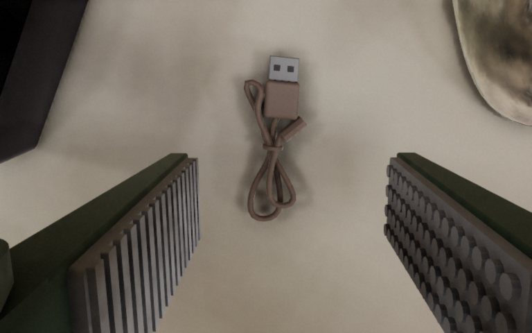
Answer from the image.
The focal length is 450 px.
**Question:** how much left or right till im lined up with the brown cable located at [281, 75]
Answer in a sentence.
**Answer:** The TCP must translate sideways to align with the brown cable located at [281, 75], by 0.3 centimetres left.

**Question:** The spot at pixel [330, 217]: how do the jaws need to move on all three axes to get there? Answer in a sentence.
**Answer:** In the tool frame, the spot at pixel [330, 217] is offset from the fingertips by 1.9 centimetres right, 3.1 centimetres down and 7.6 centimetres forward.

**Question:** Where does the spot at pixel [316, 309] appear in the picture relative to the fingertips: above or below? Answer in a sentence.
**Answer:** In the picture, the spot at pixel [316, 309] is below the fingertips.

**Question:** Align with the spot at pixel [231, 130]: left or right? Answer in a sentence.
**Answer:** To reach the spot at pixel [231, 130], the hand has to go left.

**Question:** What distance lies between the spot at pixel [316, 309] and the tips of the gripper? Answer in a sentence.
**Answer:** Measured at the fingertips, my distance to the spot at pixel [316, 309] is 10.9 centimetres.

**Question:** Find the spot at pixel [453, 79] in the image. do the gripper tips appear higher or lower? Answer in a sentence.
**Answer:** In the image, the gripper tips appear lower than the spot at pixel [453, 79].

